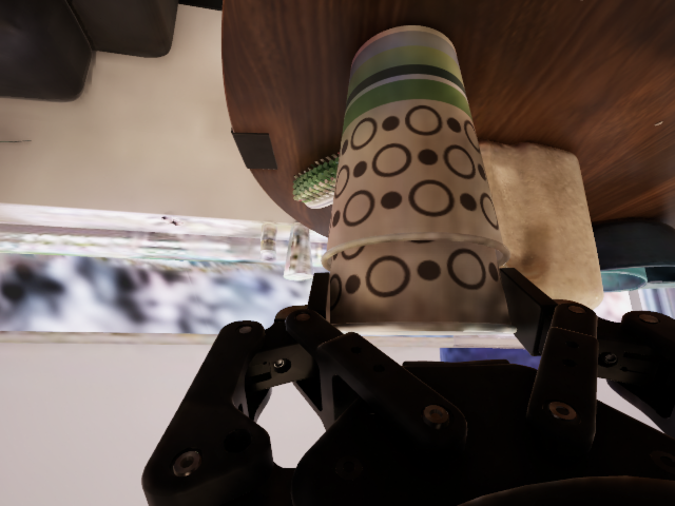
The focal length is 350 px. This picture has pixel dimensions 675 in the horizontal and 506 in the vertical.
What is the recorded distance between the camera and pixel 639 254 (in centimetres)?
37.8

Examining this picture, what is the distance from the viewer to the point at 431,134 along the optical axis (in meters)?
0.15

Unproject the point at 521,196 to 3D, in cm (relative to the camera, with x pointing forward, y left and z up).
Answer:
(25.9, -13.5, 4.1)

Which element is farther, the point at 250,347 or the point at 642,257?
the point at 642,257

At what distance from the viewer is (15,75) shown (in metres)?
0.85

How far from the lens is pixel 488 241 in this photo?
0.14 meters

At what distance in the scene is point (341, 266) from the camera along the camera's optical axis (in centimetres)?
15.2

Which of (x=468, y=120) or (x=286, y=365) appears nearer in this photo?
(x=286, y=365)

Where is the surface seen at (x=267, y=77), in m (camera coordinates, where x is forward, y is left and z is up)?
(0.208, 0.041, 0.104)

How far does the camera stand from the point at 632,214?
40.5 cm

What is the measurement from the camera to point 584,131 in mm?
255

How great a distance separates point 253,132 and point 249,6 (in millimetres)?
100

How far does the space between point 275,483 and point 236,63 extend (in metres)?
0.20

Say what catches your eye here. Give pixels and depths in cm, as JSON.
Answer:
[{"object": "scrub brush", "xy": [315, 186], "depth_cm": 28.9}, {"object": "patterned cup", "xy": [427, 187], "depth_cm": 13.9}]

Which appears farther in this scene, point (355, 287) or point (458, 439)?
point (355, 287)

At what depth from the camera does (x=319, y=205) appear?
0.33 metres

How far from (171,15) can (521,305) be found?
132.8 cm

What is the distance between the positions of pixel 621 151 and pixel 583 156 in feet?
0.09
